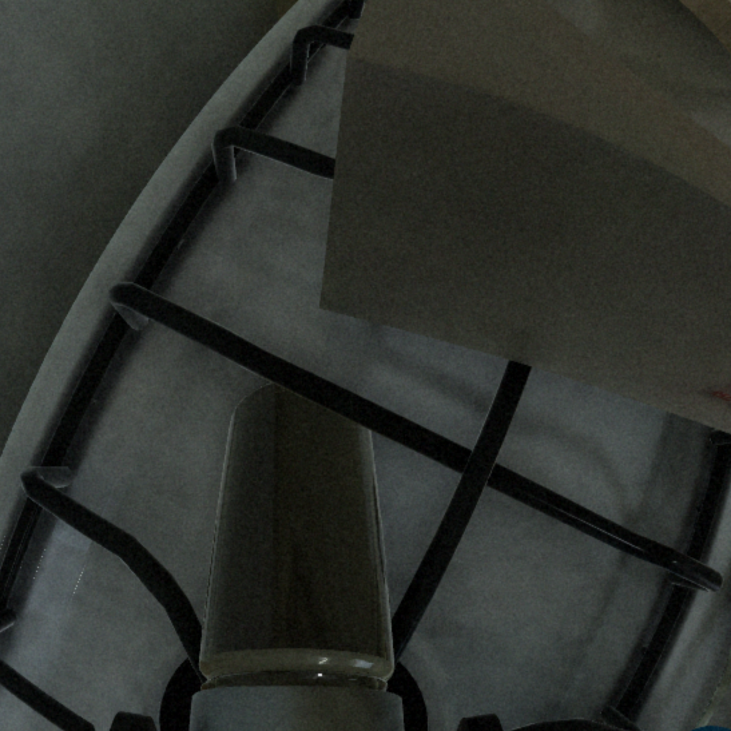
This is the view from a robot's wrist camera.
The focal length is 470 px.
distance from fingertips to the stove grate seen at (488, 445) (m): 0.078
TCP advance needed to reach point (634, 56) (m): 0.061
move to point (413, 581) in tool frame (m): right: 0.026 / up: 0.021 / forward: 0.026
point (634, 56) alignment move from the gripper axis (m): right: 0.106 / up: 0.172
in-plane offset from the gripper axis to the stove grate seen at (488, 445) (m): right: 0.044 / up: 0.052
